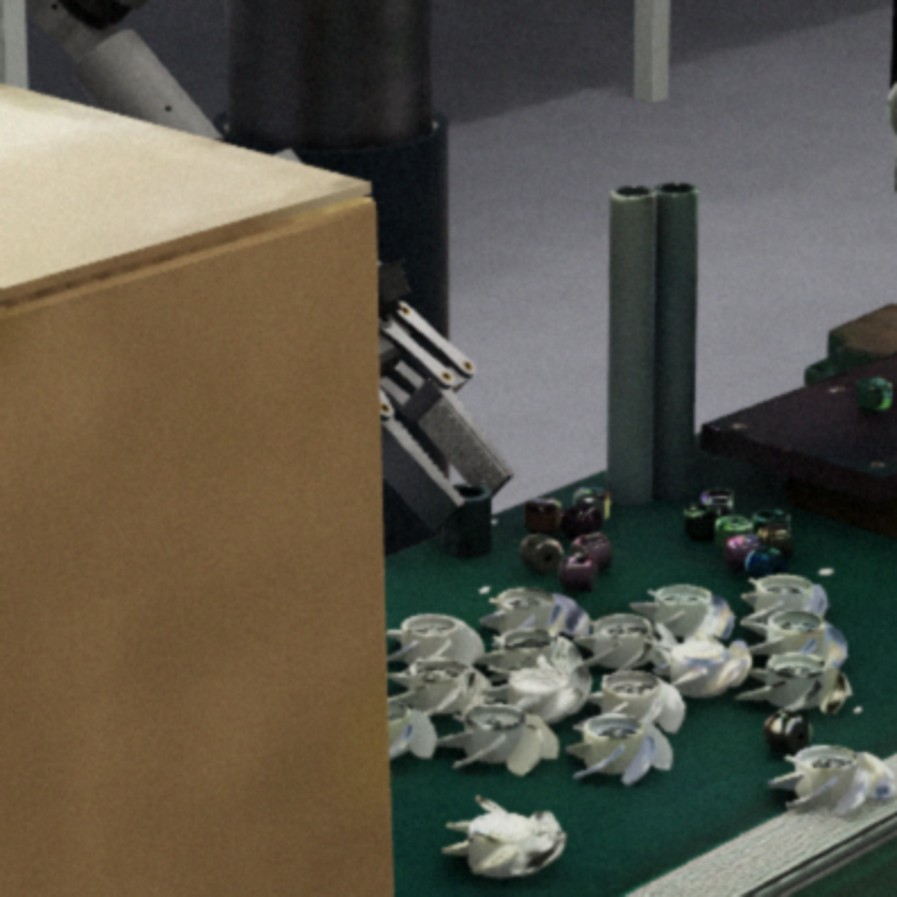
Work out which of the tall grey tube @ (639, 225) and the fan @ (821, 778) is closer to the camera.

The fan

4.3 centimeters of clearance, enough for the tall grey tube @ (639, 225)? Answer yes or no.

Yes

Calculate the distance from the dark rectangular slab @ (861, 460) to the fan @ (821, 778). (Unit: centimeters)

Approx. 34 centimeters

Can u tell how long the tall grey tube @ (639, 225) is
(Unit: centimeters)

Approx. 17 centimeters

